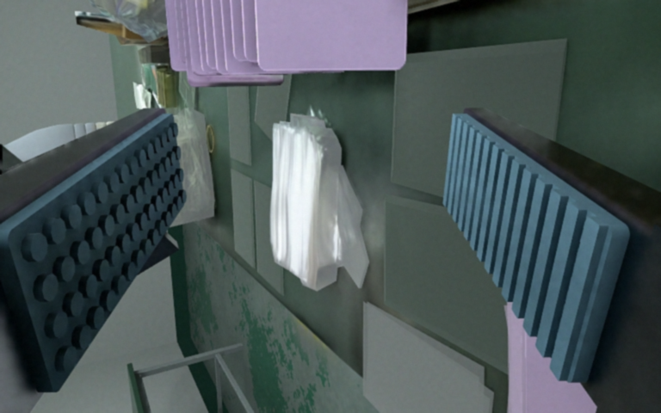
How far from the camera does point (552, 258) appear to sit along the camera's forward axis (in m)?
0.061

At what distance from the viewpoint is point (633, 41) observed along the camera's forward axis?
0.133 metres

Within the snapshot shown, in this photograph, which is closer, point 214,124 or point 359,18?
point 359,18

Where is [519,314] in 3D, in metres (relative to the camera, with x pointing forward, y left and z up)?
(0.069, -0.029, -0.016)

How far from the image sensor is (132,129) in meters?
0.085

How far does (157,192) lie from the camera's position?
91 mm

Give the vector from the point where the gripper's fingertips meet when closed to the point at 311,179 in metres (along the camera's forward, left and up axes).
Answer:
(0.175, 0.008, 0.005)

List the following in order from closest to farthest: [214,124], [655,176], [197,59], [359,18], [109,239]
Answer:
[109,239] → [655,176] → [359,18] → [197,59] → [214,124]

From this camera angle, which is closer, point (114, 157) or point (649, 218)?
point (649, 218)

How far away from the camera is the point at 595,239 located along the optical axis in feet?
0.165

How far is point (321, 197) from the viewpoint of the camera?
0.282 m

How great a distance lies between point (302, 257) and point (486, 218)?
0.230m

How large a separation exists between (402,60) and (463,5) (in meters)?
0.044

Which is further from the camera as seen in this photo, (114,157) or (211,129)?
(211,129)

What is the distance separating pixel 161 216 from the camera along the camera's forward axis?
9.3cm

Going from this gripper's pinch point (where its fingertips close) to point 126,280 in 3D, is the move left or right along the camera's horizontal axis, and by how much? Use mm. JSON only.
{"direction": "left", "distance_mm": 30}

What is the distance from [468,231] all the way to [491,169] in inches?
0.66

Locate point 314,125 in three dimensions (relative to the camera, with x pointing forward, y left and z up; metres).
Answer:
(0.293, 0.010, 0.052)

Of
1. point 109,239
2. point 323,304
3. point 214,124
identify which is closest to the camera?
point 109,239

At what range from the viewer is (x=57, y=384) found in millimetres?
56

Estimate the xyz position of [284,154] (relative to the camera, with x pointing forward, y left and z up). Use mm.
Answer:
(311, 31, 35)

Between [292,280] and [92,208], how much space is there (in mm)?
321

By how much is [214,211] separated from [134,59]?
64.5cm

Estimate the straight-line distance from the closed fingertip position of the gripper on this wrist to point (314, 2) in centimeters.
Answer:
7.9

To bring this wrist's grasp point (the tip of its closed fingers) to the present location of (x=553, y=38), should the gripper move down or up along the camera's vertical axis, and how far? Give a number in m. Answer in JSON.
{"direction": "up", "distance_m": 0.044}

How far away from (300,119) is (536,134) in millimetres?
219

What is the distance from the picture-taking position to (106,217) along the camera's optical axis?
2.64 inches
